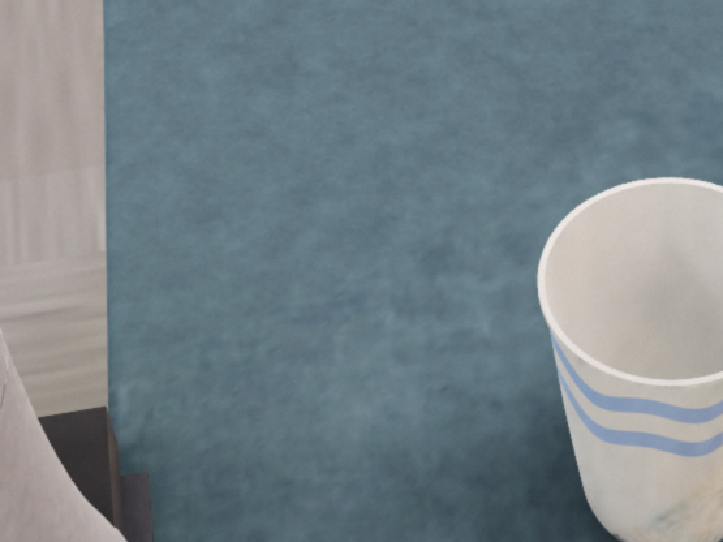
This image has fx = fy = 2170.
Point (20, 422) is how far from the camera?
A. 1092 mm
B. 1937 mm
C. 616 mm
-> C. 616 mm
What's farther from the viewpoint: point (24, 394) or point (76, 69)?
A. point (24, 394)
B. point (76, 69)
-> B. point (76, 69)
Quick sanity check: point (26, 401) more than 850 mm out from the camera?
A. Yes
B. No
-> B. No
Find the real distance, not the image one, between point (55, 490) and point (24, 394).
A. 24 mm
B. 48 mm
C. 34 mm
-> C. 34 mm
